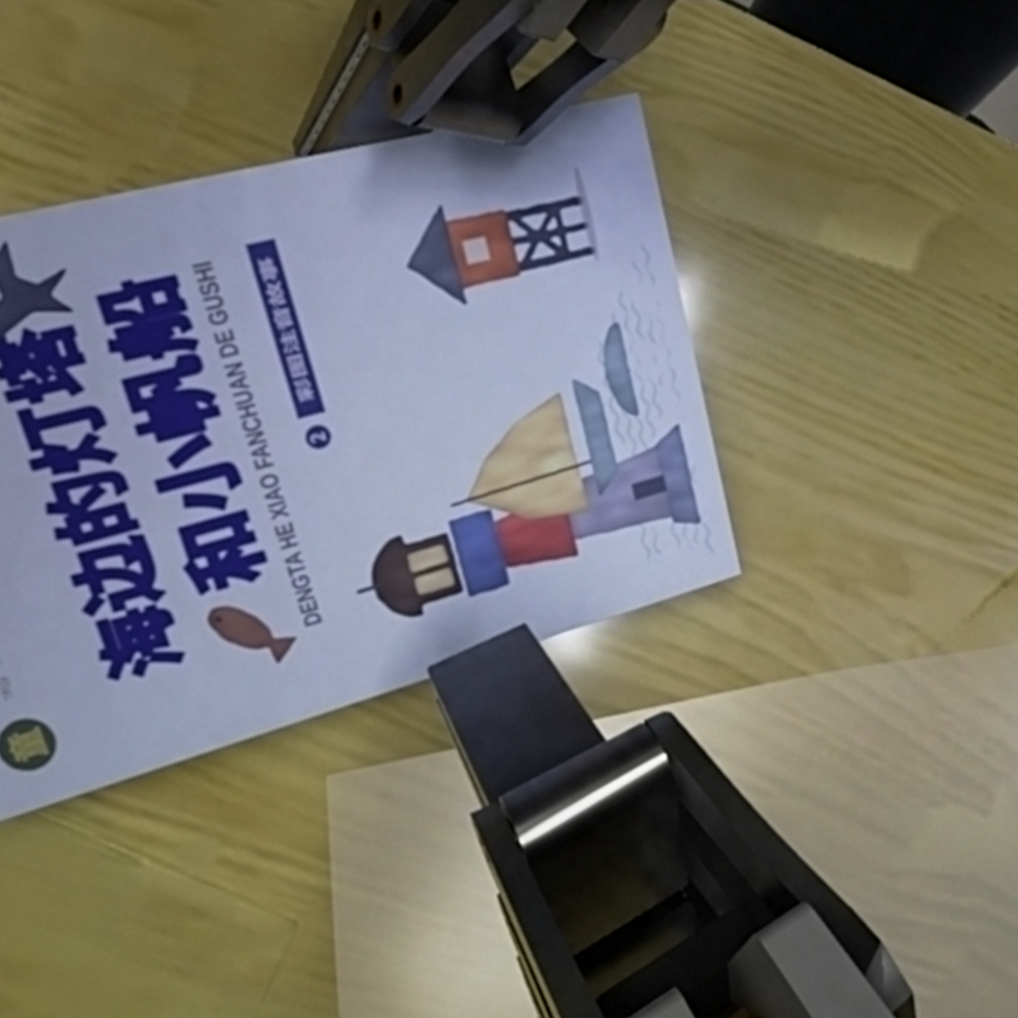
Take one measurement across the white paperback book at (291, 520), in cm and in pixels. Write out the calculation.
Actual size ≈ 14.5 cm
Opposite edges: (217, 174), (332, 710)
Apparent size = √((332 - 217)² + (710 - 174)²) = 548 px
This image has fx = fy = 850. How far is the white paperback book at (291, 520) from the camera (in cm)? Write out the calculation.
Depth = focal length · actual size / apparent size = 850 · 14.5 / 548 = 22.5 cm
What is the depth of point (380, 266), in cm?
22.4
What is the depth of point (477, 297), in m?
0.23
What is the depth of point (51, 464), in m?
0.21
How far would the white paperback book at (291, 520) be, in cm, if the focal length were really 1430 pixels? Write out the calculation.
Depth = focal length · actual size / apparent size = 1430 · 14.5 / 548 = 37.8 cm
